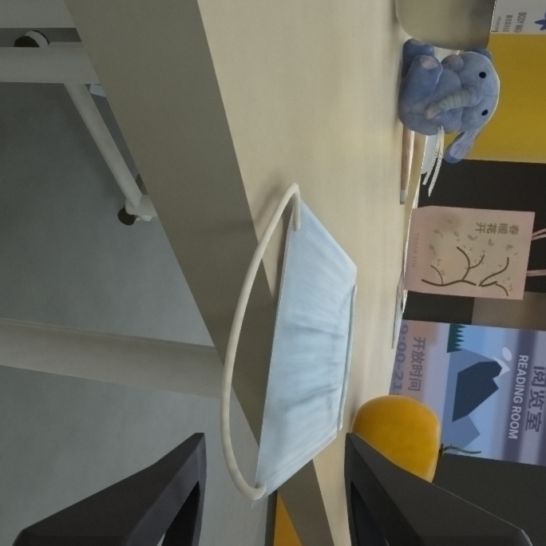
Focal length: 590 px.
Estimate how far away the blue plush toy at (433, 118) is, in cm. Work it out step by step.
Real span ≈ 8.0 cm
Edge pixels: (397, 115), (486, 123)
Apparent span = sqrt((486 - 397)^2 + (123 - 115)^2) = 89 px
Depth = focal length * real span / apparent span = 590 * 8.0 / 89 = 53.0 cm
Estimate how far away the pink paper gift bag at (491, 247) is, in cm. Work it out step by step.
Real span ≈ 14.9 cm
Edge pixels: (489, 297), (494, 209)
Apparent span = sqrt((494 - 489)^2 + (297 - 209)^2) = 88 px
Depth = focal length * real span / apparent span = 590 * 14.9 / 88 = 99.9 cm
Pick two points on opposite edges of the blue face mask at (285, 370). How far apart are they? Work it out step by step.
Real span ≈ 9.0 cm
Edge pixels: (270, 493), (307, 206)
Apparent span = sqrt((307 - 270)^2 + (493 - 206)^2) = 289 px
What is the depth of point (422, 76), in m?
0.494
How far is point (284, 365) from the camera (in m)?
0.180
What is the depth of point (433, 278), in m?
0.999
